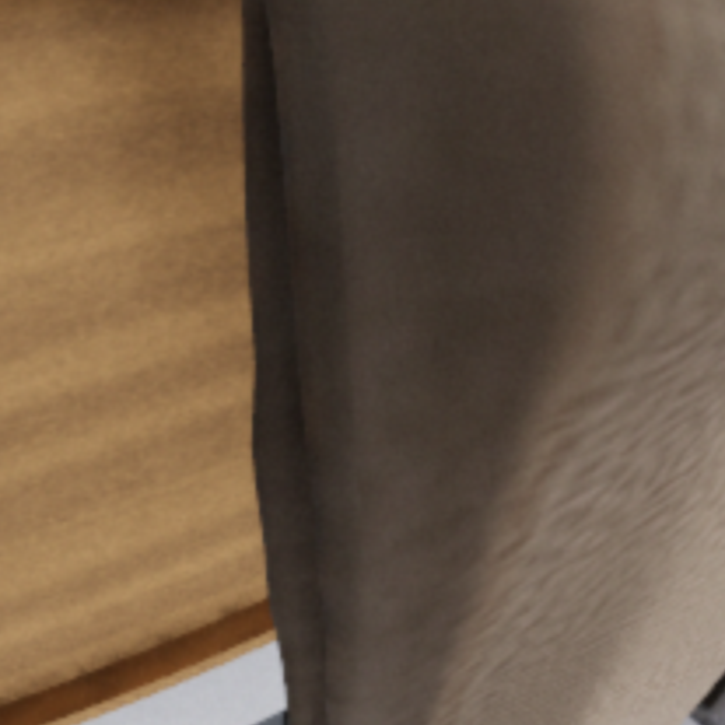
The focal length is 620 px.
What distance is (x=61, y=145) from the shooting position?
14.1 cm

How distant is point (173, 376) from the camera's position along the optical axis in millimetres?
187

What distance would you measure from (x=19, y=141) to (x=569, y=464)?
0.15 m

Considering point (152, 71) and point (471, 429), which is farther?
point (152, 71)

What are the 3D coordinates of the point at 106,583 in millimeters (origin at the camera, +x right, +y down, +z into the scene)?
(-92, 79, 200)

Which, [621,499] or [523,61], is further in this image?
[621,499]

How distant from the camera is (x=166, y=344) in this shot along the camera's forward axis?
0.18 m

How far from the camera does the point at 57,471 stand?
17.4 centimetres

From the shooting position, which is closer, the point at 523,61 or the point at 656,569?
the point at 523,61

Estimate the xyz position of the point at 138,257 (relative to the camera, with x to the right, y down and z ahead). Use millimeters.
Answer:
(-63, -31, 166)

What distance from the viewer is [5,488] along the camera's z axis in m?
0.17

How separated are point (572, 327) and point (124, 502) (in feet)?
0.64

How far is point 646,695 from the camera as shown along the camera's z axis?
7.8 centimetres

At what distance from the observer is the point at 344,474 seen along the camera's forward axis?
0.03 meters

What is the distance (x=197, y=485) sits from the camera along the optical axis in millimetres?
208

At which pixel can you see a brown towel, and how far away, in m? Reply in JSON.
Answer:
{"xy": [509, 201], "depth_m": 0.020}

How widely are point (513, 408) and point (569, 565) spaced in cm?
2.4
